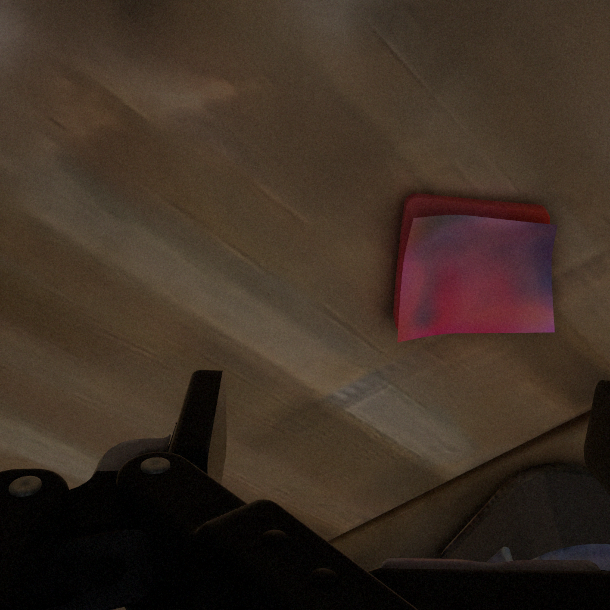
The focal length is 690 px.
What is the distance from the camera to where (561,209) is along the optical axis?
25.2cm

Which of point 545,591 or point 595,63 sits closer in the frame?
point 545,591

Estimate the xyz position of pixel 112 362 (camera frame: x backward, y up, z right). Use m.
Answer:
(-0.294, -0.025, -0.082)

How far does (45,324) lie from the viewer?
0.903ft

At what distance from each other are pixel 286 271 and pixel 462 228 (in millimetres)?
68

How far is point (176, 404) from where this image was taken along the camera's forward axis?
317mm

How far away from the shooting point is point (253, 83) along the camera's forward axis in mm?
210

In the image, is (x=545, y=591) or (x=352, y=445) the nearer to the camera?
(x=545, y=591)

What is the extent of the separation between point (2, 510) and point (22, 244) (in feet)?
0.557

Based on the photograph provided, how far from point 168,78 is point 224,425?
0.112 metres

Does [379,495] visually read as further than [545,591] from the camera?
Yes

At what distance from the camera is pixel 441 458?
0.364 m

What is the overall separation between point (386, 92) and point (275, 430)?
0.593 feet

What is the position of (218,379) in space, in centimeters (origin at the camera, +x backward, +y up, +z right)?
(-14.4, -1.6, -1.8)

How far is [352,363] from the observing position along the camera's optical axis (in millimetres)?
305

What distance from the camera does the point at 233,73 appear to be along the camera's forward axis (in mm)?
207

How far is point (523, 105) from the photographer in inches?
8.70
